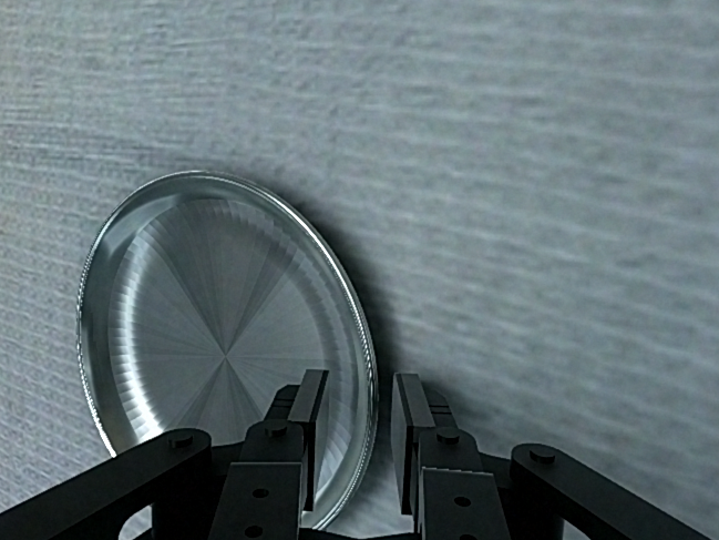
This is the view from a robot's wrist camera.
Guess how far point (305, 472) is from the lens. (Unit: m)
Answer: ~0.117 meters.
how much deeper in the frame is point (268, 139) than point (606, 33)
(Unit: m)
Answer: ~0.050 meters.
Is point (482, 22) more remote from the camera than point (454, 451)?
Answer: Yep.
